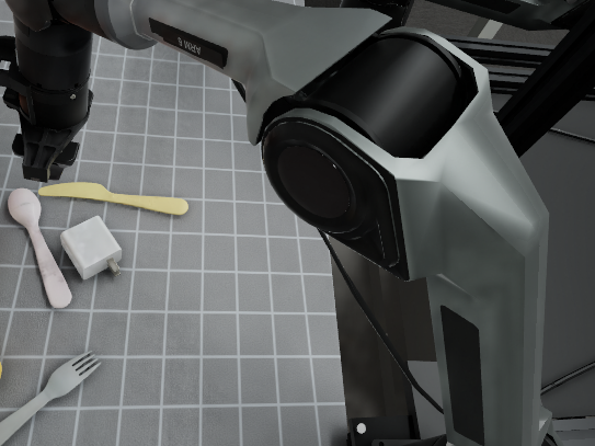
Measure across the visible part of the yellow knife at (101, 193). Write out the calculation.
Real size ≈ 16.9 cm
Opposite edges: (45, 186), (188, 206)
Apparent size = √((188 − 45)² + (206 − 186)²) = 144 px
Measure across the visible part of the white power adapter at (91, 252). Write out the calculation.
Real size ≈ 5.1 cm
Opposite edges: (73, 264), (115, 238)
Apparent size = √((115 − 73)² + (264 − 238)²) = 49 px
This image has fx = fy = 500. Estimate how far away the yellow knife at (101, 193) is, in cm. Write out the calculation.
Depth = focal length × real size / apparent size = 500 × 16.9 / 144 = 58.7 cm
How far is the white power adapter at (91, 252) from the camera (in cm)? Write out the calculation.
Depth = focal length × real size / apparent size = 500 × 5.1 / 49 = 52.0 cm
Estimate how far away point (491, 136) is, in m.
0.216
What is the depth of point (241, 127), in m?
0.696
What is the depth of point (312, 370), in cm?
53.0
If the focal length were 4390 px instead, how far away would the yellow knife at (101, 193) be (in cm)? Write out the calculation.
Depth = focal length × real size / apparent size = 4390 × 16.9 / 144 = 515.2 cm
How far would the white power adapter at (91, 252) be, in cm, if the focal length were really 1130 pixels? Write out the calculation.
Depth = focal length × real size / apparent size = 1130 × 5.1 / 49 = 117.6 cm
